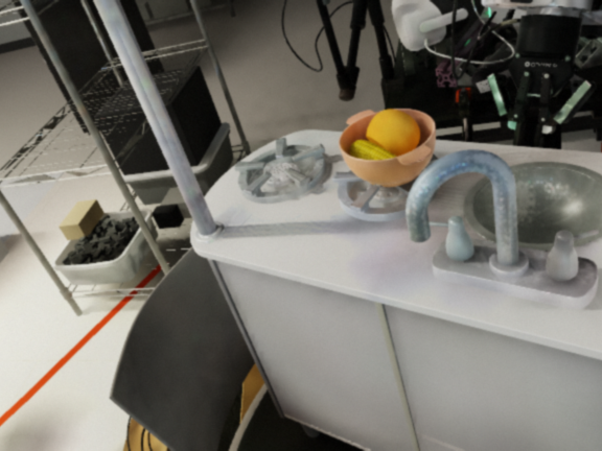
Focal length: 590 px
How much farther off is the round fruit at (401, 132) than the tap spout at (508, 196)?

Roughly 182 mm

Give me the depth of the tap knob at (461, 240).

Roughly 614 mm

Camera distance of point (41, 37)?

Roughly 1458 mm

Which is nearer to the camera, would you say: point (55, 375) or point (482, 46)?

Point (482, 46)

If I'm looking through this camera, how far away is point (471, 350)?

Roughly 628 mm

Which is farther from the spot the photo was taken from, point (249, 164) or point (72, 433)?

Point (72, 433)

